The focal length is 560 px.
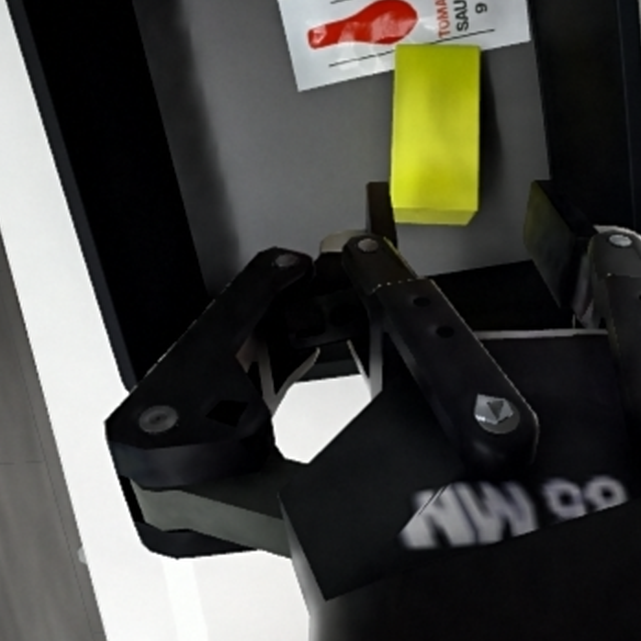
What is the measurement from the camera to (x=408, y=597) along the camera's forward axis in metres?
0.050

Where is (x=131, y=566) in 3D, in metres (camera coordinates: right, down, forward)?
(-0.090, 0.116, 0.287)

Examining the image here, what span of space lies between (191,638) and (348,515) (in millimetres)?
265

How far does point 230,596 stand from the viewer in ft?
0.937

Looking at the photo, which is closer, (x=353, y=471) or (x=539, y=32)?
(x=353, y=471)

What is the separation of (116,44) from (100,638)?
63.84 inches

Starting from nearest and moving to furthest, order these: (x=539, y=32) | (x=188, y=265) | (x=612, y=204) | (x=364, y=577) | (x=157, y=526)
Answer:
(x=364, y=577) → (x=157, y=526) → (x=612, y=204) → (x=539, y=32) → (x=188, y=265)

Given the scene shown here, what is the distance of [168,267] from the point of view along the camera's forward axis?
0.213 meters

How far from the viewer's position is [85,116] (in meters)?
0.178

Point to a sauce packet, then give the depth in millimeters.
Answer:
(362,26), 188 millimeters

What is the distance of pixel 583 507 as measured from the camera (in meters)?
0.073

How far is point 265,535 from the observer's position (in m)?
0.085

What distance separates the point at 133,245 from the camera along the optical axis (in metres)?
0.195

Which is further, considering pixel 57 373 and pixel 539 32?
pixel 57 373

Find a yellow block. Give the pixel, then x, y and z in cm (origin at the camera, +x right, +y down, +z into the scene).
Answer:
(417, 164), at (3.3, -5.4, 18.7)

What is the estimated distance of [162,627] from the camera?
0.974 feet

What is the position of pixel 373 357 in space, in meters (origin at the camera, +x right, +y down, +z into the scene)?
(0.011, 0.007, 0.114)

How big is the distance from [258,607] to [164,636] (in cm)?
5.2

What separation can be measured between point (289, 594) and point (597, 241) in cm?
22.9
